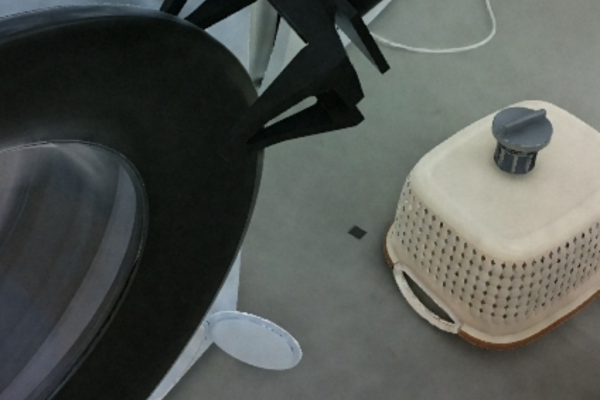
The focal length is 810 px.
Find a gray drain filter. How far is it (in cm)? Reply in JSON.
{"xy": [510, 136], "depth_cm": 91.2}
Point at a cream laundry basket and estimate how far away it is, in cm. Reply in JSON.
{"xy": [473, 184], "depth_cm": 94.1}
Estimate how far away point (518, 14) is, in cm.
138.2
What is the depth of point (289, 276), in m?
1.040
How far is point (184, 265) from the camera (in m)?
0.609
